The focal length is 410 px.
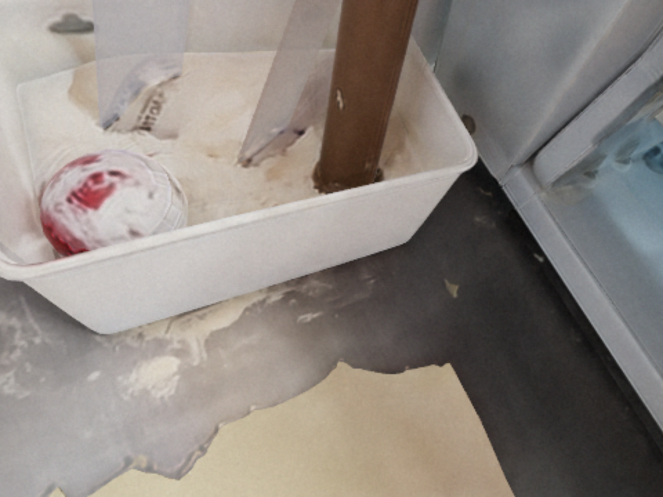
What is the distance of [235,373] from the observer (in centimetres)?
20.7

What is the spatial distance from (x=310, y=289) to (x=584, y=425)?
179mm

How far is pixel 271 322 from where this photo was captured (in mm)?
220

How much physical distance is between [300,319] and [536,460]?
0.150 metres

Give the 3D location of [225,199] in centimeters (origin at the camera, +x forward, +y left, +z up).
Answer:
(19.4, 4.9, 2.3)

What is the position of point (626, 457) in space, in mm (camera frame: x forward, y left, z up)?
(220, -171, -121)

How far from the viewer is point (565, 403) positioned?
0.228 metres

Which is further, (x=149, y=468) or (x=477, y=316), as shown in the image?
(x=477, y=316)

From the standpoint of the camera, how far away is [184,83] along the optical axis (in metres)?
0.191

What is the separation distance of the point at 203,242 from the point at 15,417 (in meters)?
0.120

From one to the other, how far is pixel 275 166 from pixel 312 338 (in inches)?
3.65

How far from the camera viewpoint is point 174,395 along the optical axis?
19.9 centimetres

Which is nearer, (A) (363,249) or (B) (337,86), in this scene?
(B) (337,86)

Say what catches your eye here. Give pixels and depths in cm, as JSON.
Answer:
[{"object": "brown rolling pin", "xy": [351, 106], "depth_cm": 18.0}, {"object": "clear ruler", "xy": [261, 129], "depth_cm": 19.6}, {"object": "long ruler", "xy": [130, 58], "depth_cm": 17.1}]

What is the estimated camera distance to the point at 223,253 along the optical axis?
16.7cm

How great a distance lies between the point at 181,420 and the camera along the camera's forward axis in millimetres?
195

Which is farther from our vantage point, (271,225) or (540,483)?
(540,483)

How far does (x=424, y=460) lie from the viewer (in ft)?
0.661
